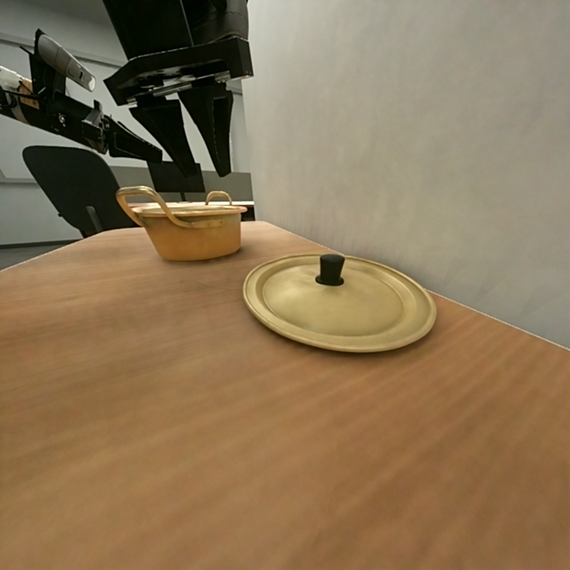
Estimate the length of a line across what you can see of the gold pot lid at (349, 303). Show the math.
True size: about 15.2 cm
Opposite edges: (242, 288), (435, 316)
Apparent size = sqrt((435 - 242)^2 + (316 - 288)^2) = 195 px
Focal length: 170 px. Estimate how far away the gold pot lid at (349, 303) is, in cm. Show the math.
Depth = focal length * true size / apparent size = 170 * 15.2 / 195 = 13.3 cm
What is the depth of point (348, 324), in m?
0.122
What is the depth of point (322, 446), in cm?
6.6
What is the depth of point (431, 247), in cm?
16.7
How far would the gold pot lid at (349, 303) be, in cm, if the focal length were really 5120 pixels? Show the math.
Depth = focal length * true size / apparent size = 5120 * 15.2 / 195 = 399.1 cm
